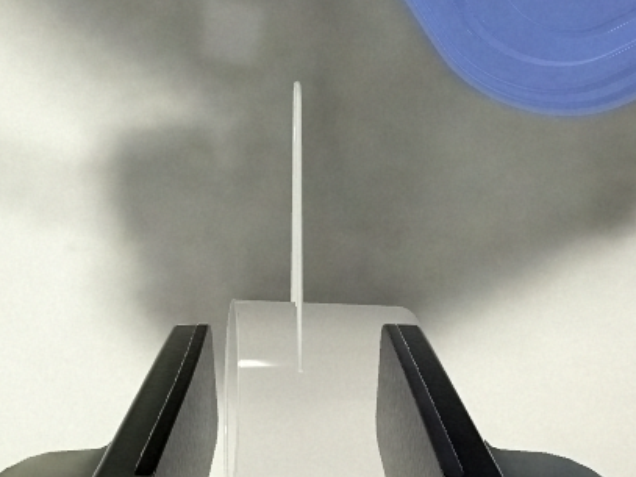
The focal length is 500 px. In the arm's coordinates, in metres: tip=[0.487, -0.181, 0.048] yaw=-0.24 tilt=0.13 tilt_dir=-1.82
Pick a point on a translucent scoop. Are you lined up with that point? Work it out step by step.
Translucent scoop: pixel (307, 429)
Where the gripper would land: (295, 249)
Gap right in the image ~ 0.003 m
Gap up in the image ~ -0.027 m
Image right, in the arm's axes = (cos(yaw), sin(yaw)) = (cos(-0.24), sin(-0.24)) = (0.971, -0.238)
Image up, in the arm's axes = (-sin(yaw), cos(yaw)) = (0.238, 0.971)
Move = gap right * image right + gap up * image up = 0.003 * (0.971, -0.238) + (-0.027) * (0.238, 0.971) = (-0.004, -0.027) m
Target = tip + move = (0.487, -0.181) + (-0.004, -0.027) = (0.483, -0.208) m
Length of the move = sqrt((-0.004)**2 + (-0.027)**2) = 0.027 m
Lined up (within 0.02 m)? 0.027 >= 0.02, so no
